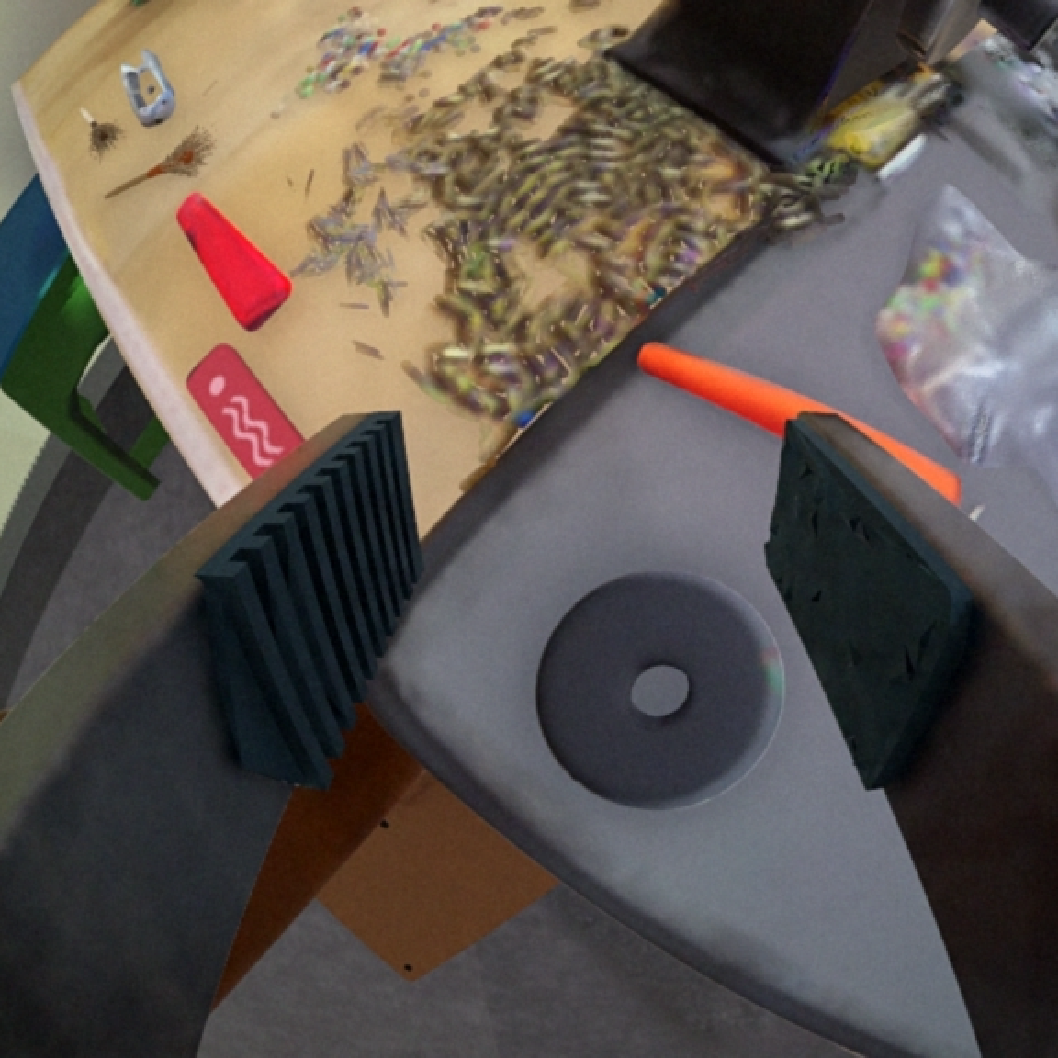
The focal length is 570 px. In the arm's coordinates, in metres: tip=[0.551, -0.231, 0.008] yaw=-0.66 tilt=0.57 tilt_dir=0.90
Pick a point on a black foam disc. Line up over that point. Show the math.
Black foam disc: at (636, 618)
Where the gripper would land: (590, 535)
Gap right in the image ~ 0.012 m
Gap up in the image ~ -0.021 m
Image right, in the arm's axes = (cos(yaw), sin(yaw)) = (cos(-0.66), sin(-0.66)) = (0.790, -0.613)
Image up, in the arm's axes = (-sin(yaw), cos(yaw)) = (0.613, 0.790)
Move = gap right * image right + gap up * image up = 0.012 * (0.790, -0.613) + (-0.021) * (0.613, 0.790) = (-0.003, -0.024) m
Goal = tip + move = (0.551, -0.231) + (-0.003, -0.024) = (0.548, -0.255) m
Distance to move = sqrt((-0.003)**2 + (-0.024)**2) = 0.024 m
Already lined up (within 0.02 m)? 0.024 >= 0.02, so no
